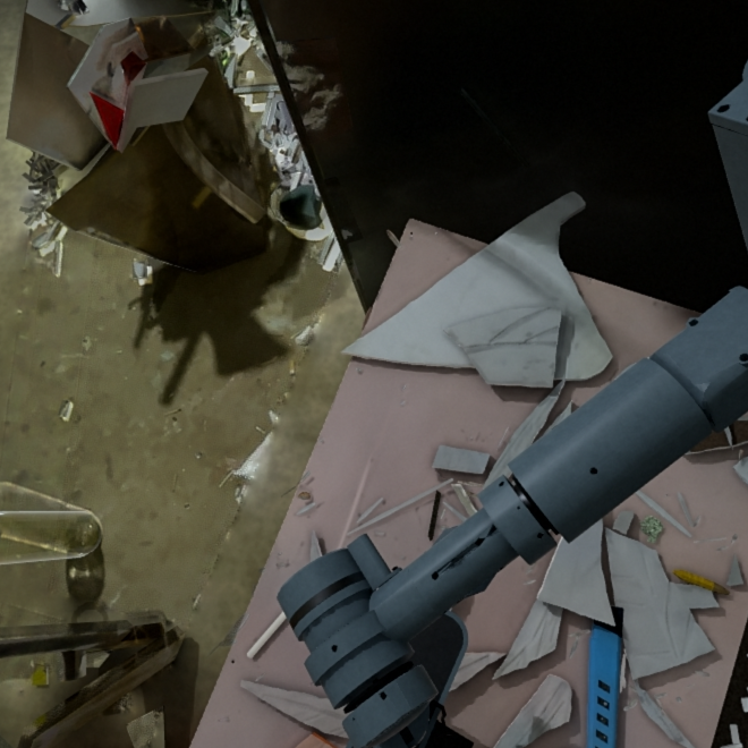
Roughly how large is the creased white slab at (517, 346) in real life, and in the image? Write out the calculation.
Real size ≈ 10.3 cm
Edges: (460, 346), (556, 346)
Size in pixels = 556 - 460 = 96 px
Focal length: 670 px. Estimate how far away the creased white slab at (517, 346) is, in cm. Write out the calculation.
Distance from the camera = focal length × real size / size in pixels = 670 × 10.3 / 96 = 71.9 cm
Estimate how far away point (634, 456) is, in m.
0.338
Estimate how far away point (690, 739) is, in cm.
63.6
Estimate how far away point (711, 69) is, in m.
0.773
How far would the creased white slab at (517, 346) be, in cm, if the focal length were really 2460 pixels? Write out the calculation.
Distance from the camera = focal length × real size / size in pixels = 2460 × 10.3 / 96 = 263.9 cm
